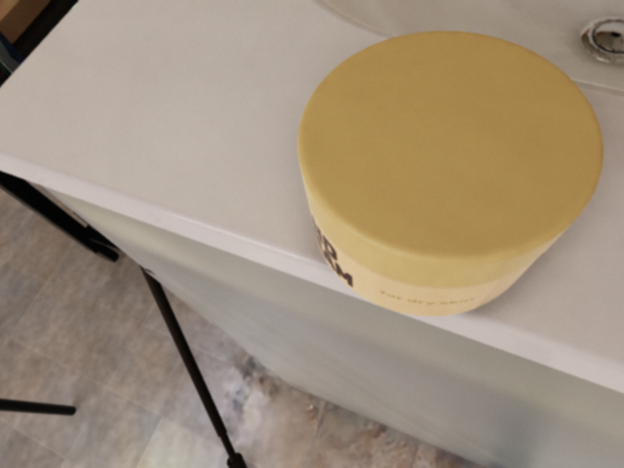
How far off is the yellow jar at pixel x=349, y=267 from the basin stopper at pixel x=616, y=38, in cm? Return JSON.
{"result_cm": 36}
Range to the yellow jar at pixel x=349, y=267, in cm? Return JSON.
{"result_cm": 11}
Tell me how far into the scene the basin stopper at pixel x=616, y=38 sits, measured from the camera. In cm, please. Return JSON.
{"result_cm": 34}
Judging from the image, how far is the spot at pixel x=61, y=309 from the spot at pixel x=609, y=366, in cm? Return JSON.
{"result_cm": 126}
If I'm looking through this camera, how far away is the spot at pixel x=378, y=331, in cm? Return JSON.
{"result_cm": 20}
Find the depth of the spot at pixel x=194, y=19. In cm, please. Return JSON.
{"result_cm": 20}
